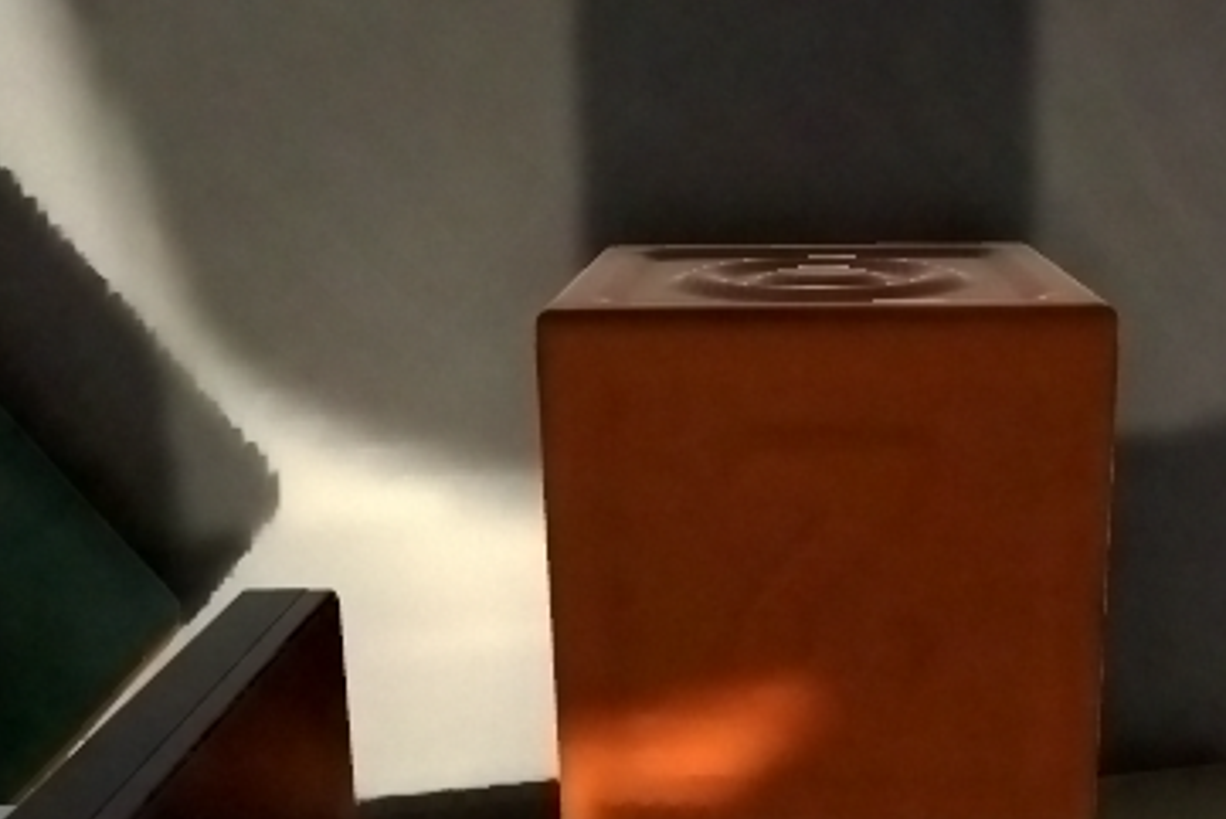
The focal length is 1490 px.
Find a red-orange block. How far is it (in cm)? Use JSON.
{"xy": [928, 443], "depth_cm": 13.7}
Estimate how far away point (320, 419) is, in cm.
19.0
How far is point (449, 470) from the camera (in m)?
0.192
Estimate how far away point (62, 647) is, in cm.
16.5
